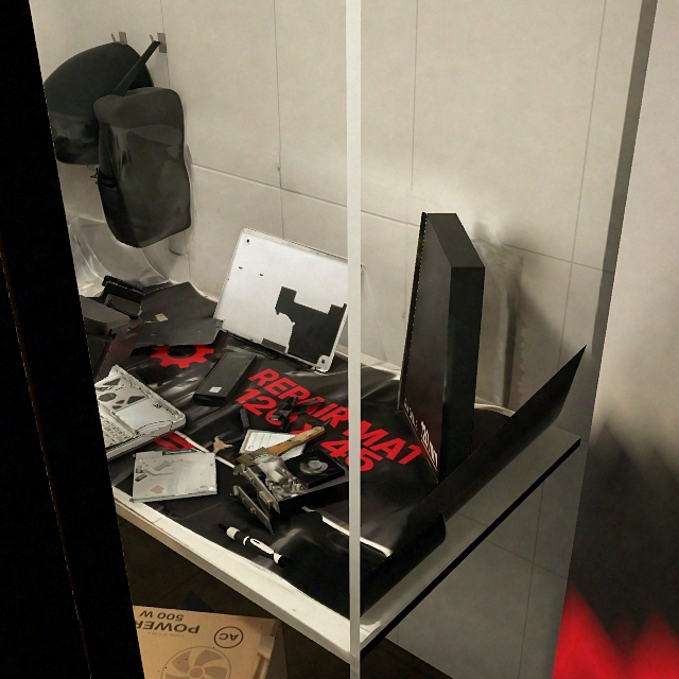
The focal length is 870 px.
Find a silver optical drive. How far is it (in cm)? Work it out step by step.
Location: (171, 471)
Edge pixels: (133, 477), (216, 471)
Size in pixels = √((216 − 133)² + (477 − 471)²) = 83 px
Physical size ≈ 12.7 cm
Depth = focal length × physical size ÷ size in pixels = 870 × 12.7 ÷ 83 = 133.1 cm
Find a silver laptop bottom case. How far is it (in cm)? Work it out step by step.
Location: (300, 292)
Edge pixels: (268, 350), (303, 246)
Size in pixels = √((303 − 268)² + (350 − 246)²) = 110 px
Physical size ≈ 21.8 cm
Depth = focal length × physical size ÷ size in pixels = 870 × 21.8 ÷ 110 = 172.4 cm
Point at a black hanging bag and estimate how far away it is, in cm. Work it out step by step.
Location: (149, 203)
Edge pixels: (130, 69), (145, 247)
Size in pixels = √((145 − 130)² + (247 − 69)²) = 179 px
Physical size ≈ 35.1 cm
Depth = focal length × physical size ÷ size in pixels = 870 × 35.1 ÷ 179 = 170.6 cm
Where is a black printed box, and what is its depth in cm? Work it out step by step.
Location: (437, 410)
Edge pixels: (430, 469), (450, 213)
Size in pixels = √((450 − 430)² + (469 − 213)²) = 257 px
Physical size ≈ 39.6 cm
Depth = focal length × physical size ÷ size in pixels = 870 × 39.6 ÷ 257 = 134.1 cm
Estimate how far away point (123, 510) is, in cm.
130.8
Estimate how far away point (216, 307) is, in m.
1.821
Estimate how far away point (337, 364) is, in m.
1.683
